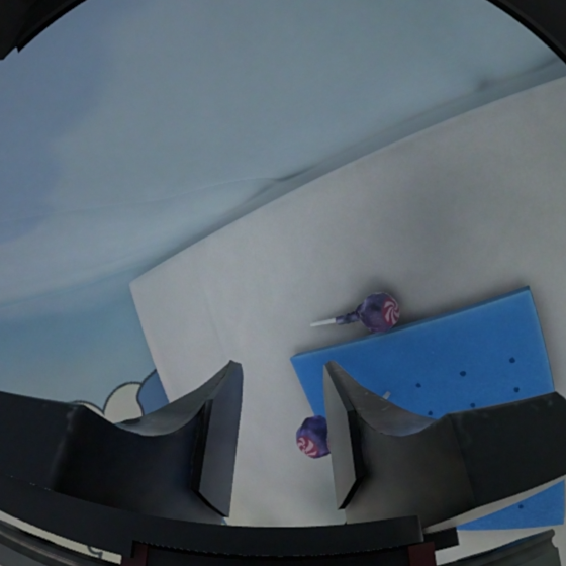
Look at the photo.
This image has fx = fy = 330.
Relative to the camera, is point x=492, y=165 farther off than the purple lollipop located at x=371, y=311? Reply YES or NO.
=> NO
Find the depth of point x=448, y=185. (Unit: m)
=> About 0.175 m
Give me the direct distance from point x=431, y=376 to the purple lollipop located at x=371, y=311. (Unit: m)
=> About 0.061 m
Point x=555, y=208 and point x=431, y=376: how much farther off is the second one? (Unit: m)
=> About 0.063 m
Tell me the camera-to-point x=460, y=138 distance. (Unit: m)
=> About 0.162 m
